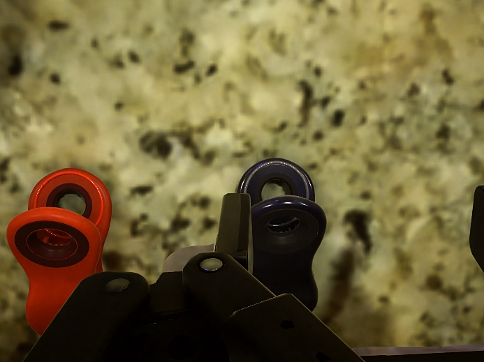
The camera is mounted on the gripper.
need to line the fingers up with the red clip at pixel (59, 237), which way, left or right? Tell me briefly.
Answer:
Easy: left.
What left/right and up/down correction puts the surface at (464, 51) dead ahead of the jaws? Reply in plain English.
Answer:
60 mm to the right and 31 mm up in the gripper's frame.
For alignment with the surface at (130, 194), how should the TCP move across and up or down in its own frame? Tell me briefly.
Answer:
Go 82 mm to the left and 26 mm down.
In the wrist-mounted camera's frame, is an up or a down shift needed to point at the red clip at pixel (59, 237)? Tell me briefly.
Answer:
Move down in the image.
